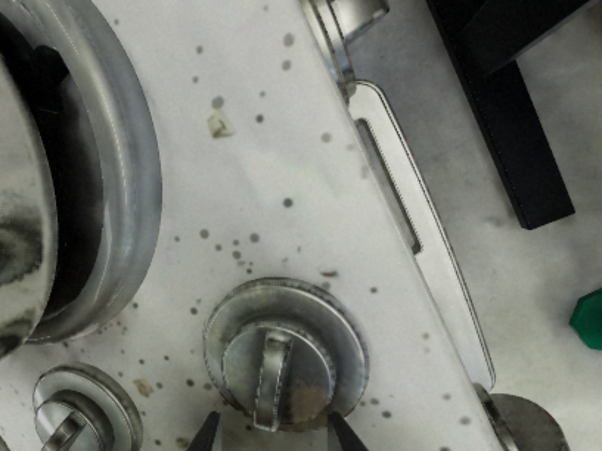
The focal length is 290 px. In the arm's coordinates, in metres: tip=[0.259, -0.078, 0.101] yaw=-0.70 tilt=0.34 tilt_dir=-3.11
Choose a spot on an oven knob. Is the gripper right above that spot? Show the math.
Oven knob: at (362, 2)
Going straight down, the gripper lands at: (283, 401)
Offset right in the picture ≈ 0.014 m
Offset up in the picture ≈ 0.117 m
Picture right, in the arm's axes = (cos(yaw), sin(yaw)) = (cos(-0.70), sin(-0.70)) = (0.765, -0.644)
Picture up, in the arm's axes = (-sin(yaw), cos(yaw)) = (0.644, 0.765)
Move = offset right · picture right + offset up · picture up = 0.014 · (0.765, -0.644) + 0.117 · (0.644, 0.765) = (0.086, 0.080) m
Target = tip + move = (0.259, -0.078) + (0.086, 0.080) = (0.345, 0.002) m
Distance to move = √(0.086² + 0.080²) = 0.117 m
Lined up (within 0.02 m)? 0.117 ≥ 0.02, so no
